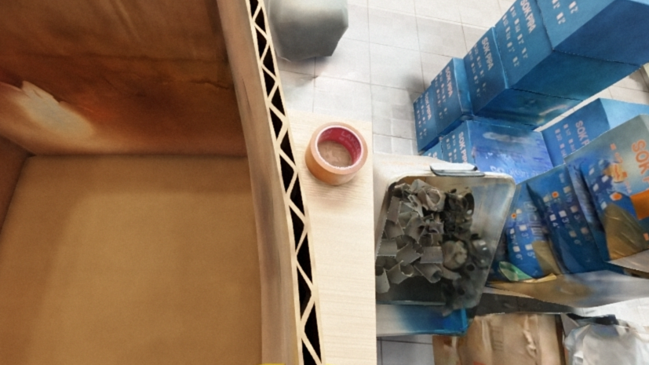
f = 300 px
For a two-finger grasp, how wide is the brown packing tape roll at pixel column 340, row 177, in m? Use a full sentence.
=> The real width of the brown packing tape roll at pixel column 340, row 177 is roughly 0.09 m.
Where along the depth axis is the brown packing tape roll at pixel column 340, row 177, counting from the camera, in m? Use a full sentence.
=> The brown packing tape roll at pixel column 340, row 177 is at a depth of 0.49 m.
